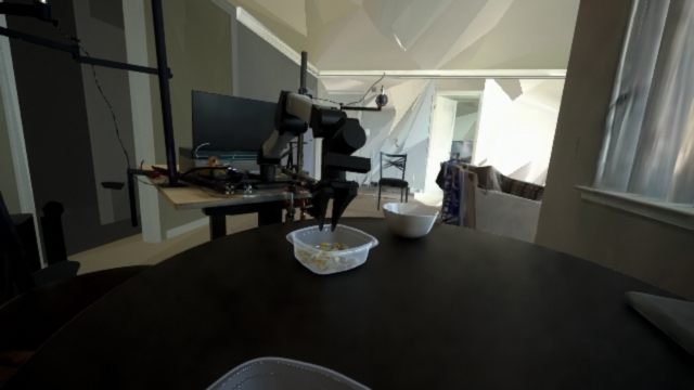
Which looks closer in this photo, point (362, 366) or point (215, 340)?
point (362, 366)

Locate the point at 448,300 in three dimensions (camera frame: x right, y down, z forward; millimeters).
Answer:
(178, 185, 481)

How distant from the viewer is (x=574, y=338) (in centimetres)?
40.1

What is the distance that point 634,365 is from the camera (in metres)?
0.355

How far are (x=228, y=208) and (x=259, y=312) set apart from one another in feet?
2.080

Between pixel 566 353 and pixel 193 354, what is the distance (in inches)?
19.01

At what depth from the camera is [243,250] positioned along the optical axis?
0.639 meters

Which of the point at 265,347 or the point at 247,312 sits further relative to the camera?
the point at 247,312

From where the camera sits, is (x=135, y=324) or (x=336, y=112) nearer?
(x=135, y=324)

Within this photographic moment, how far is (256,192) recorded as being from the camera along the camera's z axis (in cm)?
97.9

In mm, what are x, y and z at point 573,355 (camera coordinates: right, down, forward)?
(302, 215, 366)

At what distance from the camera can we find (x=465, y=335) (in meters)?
0.394

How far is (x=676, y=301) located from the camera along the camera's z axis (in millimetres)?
473

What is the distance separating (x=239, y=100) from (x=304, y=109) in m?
0.729

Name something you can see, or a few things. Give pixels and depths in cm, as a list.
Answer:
- clear plastic container [313,236]: 66.3 cm
- white bowl [415,226]: 75.1 cm

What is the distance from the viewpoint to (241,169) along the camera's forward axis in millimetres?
1328

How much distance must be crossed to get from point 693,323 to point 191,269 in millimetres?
834

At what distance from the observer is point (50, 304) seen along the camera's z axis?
0.853m
